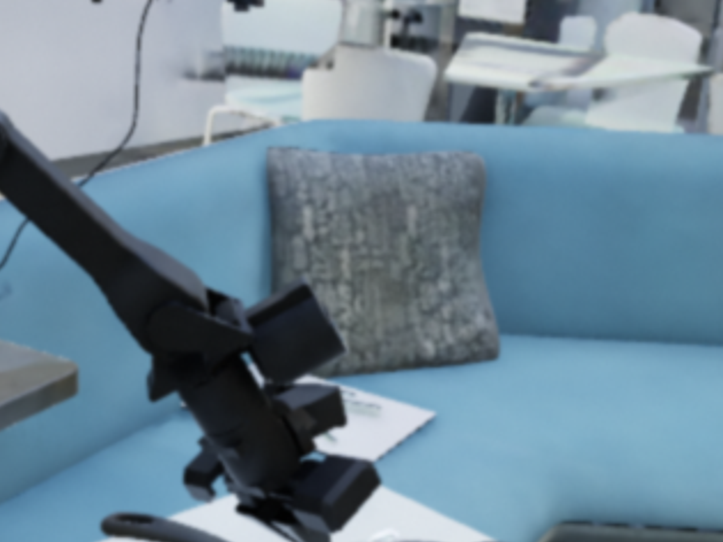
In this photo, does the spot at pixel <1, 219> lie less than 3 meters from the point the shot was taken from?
yes
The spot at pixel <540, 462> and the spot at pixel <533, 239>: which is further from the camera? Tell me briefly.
Farther: the spot at pixel <533, 239>
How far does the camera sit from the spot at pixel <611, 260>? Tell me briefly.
About 2.21 meters from the camera.
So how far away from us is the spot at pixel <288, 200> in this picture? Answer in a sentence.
It's roughly 1.95 meters from the lens.
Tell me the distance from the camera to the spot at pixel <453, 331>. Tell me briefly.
Depth: 2.05 meters.
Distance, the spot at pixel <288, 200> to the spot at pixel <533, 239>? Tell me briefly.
Somewhere around 0.47 meters.
